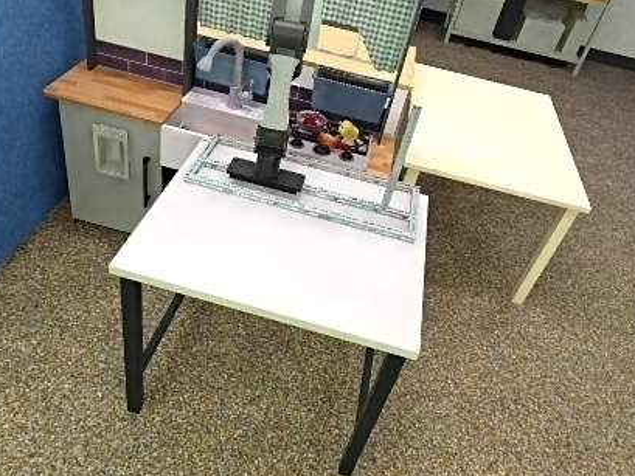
the blue bin seen at <365, 106> range from camera (m): 1.75
the faucet seen at <213, 51> compared to pixel <567, 284>, nearer: faucet seen at <213, 51>
camera range to pixel <270, 329> (m): 1.81
pixel <56, 431> depth (m): 1.43
pixel <555, 329> distance to camera (m): 2.07
